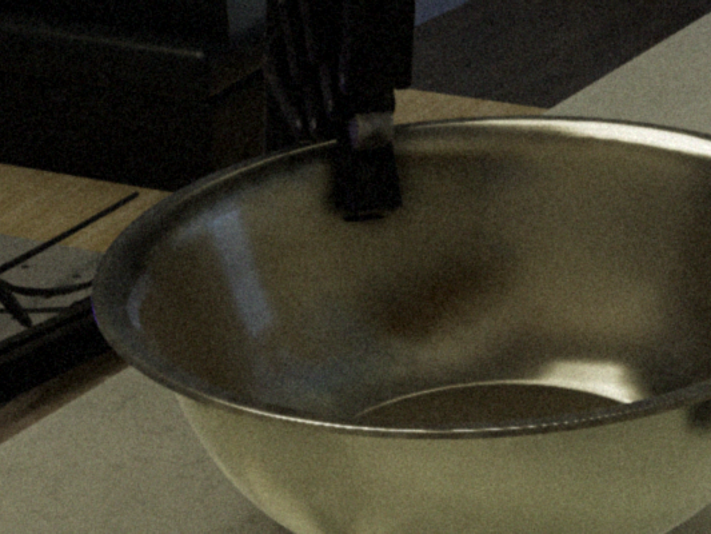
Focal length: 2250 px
The real-world distance between point 131,134 and point 186,358 is approximately 0.870 m.
The range from the camera to point 614,383 is 0.908 m.
Between point 690,499 and point 7,122, the one that comes first in depth is point 690,499.
